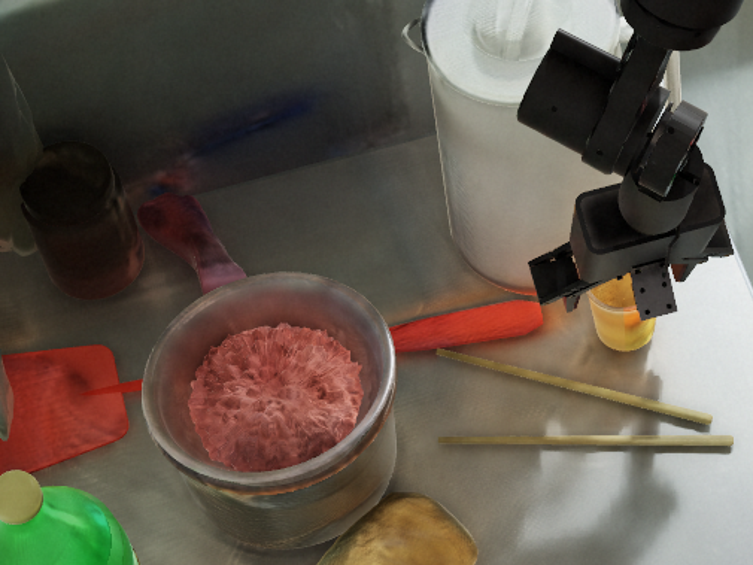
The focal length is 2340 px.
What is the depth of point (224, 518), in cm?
171.0
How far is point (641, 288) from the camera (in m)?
1.631
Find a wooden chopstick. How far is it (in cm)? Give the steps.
Pixel: (631, 440)
Endpoints: (438, 440), (733, 440)
Span in pixels = 733 - 438 = 295 px
Real span ≈ 22.3 cm
Distance = focal length * real span / span in pixels = 2340 * 22.3 / 295 = 176.9 cm
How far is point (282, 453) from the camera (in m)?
1.660
